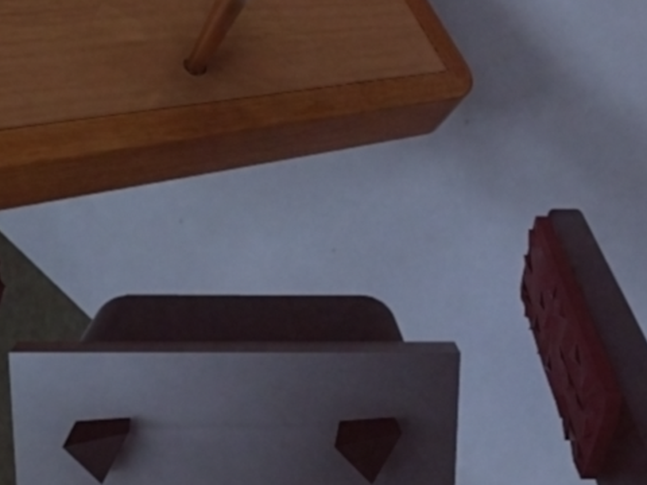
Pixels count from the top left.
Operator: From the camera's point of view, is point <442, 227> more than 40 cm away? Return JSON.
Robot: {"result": false}
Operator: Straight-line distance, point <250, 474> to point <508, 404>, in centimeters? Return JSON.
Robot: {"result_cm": 26.8}
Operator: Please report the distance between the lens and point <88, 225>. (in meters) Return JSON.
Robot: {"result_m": 0.400}
